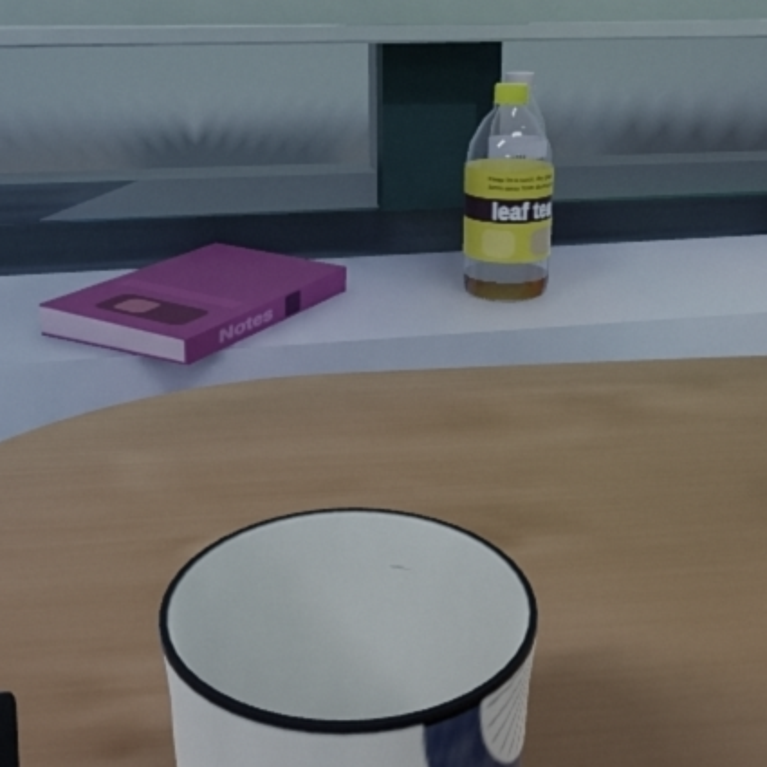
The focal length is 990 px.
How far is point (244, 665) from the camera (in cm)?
24.3
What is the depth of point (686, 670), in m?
0.34
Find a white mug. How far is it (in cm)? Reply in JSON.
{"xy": [383, 643], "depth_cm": 25.7}
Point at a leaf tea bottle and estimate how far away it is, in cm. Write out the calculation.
Location: (515, 246)
Endpoints: (508, 83), (508, 301)
Apparent span = 301 − 83 = 218 px
Real span ≈ 20.3 cm
Distance from the camera = focal length × real span / apparent span = 990 × 20.3 / 218 = 92.2 cm
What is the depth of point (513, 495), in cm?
46.0
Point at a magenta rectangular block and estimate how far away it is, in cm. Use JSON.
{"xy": [166, 302], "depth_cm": 87.0}
